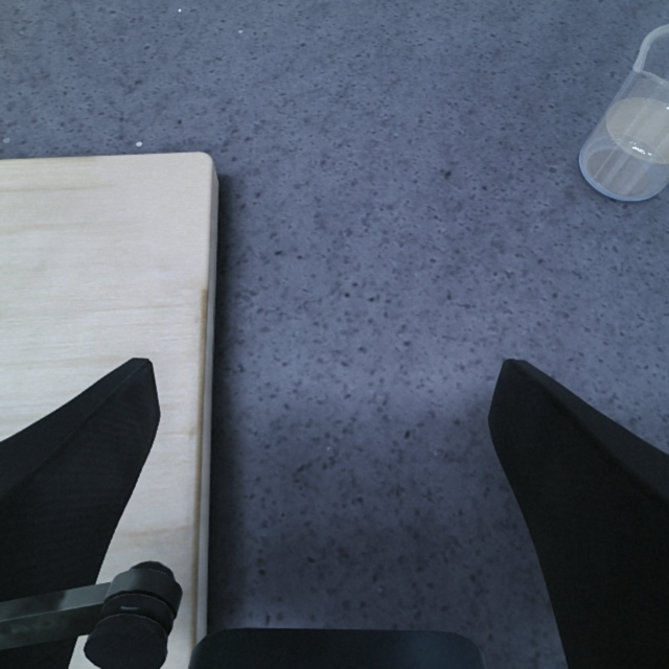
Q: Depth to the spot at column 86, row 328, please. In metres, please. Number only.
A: 0.177
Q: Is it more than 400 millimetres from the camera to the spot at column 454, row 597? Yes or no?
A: No.
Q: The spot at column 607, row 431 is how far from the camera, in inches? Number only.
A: 3.6
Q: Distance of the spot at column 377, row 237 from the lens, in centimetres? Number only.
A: 22.3
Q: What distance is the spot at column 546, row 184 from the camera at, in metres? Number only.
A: 0.241
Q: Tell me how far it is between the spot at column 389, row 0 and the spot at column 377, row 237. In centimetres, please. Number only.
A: 18.1
